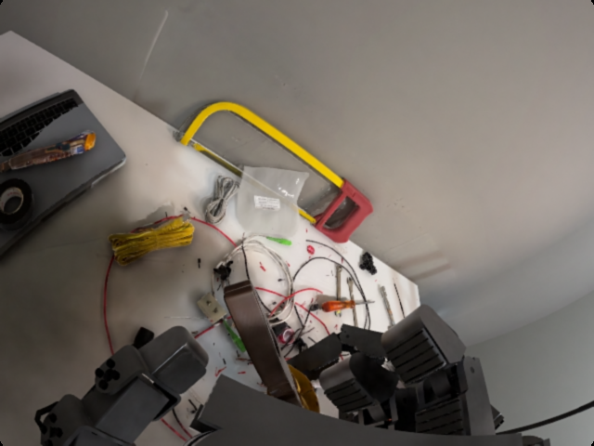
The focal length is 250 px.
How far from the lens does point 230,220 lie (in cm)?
44.2

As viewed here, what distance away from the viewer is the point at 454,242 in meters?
0.64

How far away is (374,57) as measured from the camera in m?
0.33

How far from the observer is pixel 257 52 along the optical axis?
0.34 m

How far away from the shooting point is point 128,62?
33.8cm

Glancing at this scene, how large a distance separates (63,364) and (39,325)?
0.175 ft

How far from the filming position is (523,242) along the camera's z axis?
2.003 ft

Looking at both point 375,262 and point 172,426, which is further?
point 375,262

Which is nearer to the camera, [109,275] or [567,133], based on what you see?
[109,275]

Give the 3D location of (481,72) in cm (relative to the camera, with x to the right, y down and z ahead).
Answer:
(31.5, -25.7, 30.0)

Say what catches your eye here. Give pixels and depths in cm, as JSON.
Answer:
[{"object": "white fibre cable coil", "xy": [265, 247], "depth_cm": 46.1}, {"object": "cream socket block", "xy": [209, 309], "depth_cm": 32.3}, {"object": "translucent plastic bag", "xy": [275, 190], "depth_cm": 51.2}]

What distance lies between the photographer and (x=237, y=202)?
472 mm

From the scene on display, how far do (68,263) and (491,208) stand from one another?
857mm

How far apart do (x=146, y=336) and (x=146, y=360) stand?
0.716 ft

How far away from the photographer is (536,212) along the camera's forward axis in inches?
20.00

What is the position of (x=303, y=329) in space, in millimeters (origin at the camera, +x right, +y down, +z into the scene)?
(12, 190, 428)

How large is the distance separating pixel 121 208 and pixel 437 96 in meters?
0.54

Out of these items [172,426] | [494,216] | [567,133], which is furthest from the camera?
[494,216]
